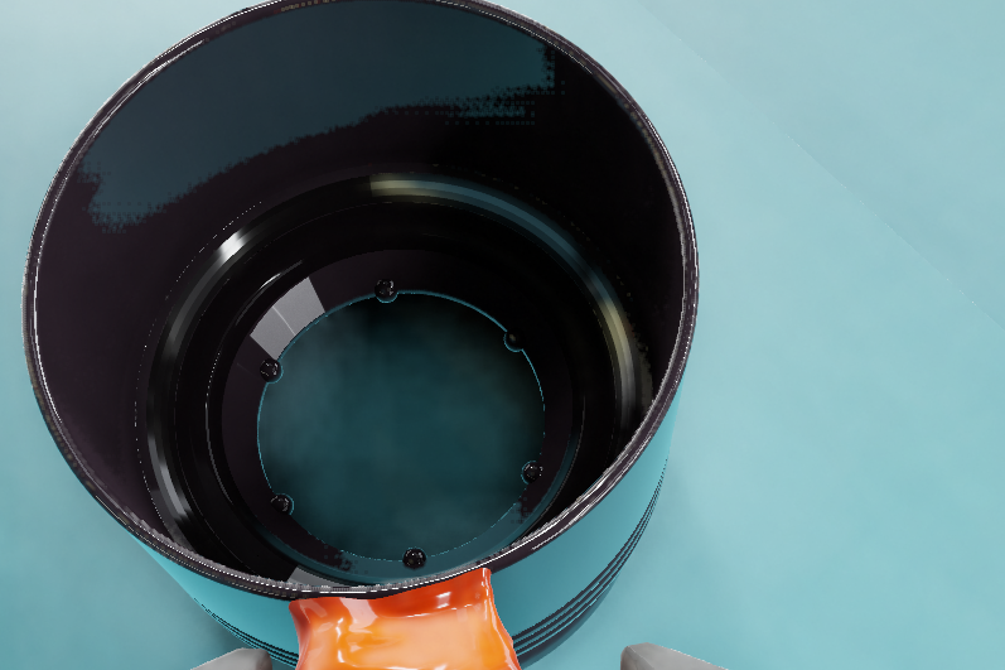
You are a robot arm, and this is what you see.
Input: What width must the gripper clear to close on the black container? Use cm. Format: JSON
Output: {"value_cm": 6.7}
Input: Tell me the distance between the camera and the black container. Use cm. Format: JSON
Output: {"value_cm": 20.6}
